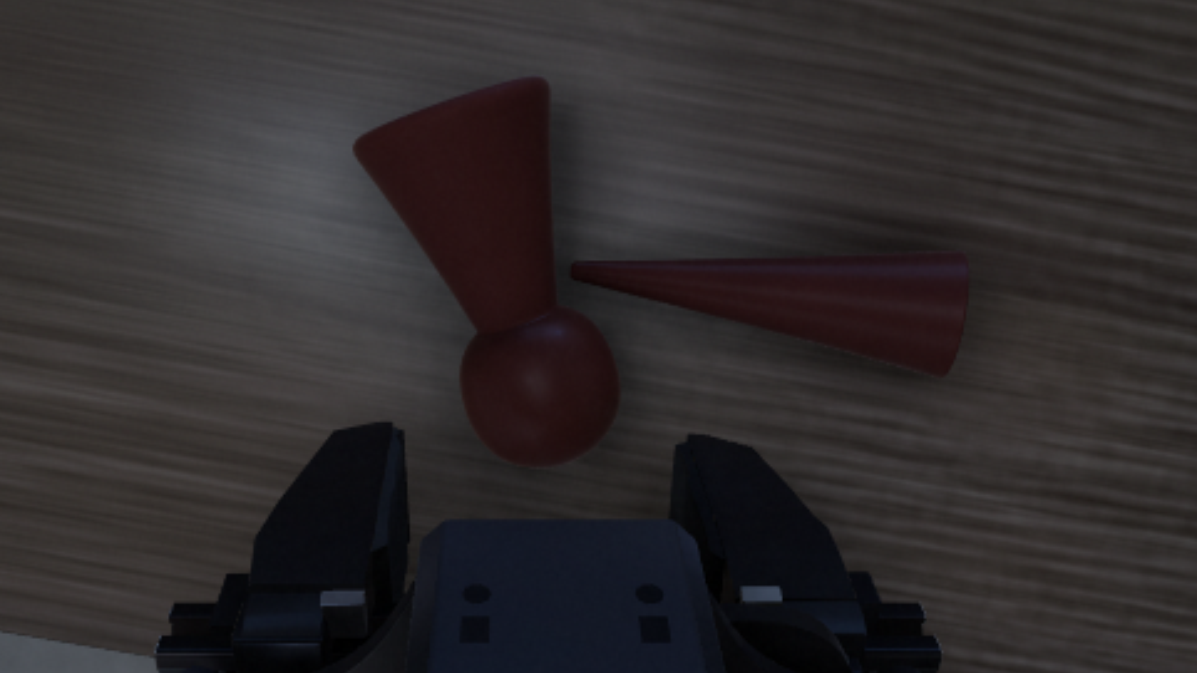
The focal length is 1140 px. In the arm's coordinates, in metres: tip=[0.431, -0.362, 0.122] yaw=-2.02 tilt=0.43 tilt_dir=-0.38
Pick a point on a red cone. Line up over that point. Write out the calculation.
Red cone: at (833, 299)
Where the gripper would land: (541, 459)
Error right in the image ≈ 0.055 m
Error up in the image ≈ 0.030 m
Image right, in the arm's axes = (cos(yaw), sin(yaw)) = (cos(-2.02), sin(-2.02)) = (-0.434, -0.901)
Image up, in the arm's axes = (-sin(yaw), cos(yaw)) = (0.901, -0.434)
Move = error right × image right + error up × image up = 0.055 × (-0.434, -0.901) + 0.030 × (0.901, -0.434) = (0.003, -0.063) m
Target = tip + move = (0.431, -0.362) + (0.003, -0.063) = (0.434, -0.425) m
Length of the move = √(0.003² + (-0.063)²) = 0.063 m
Lined up already (within 0.02 m)? 0.063 ≥ 0.02, so no
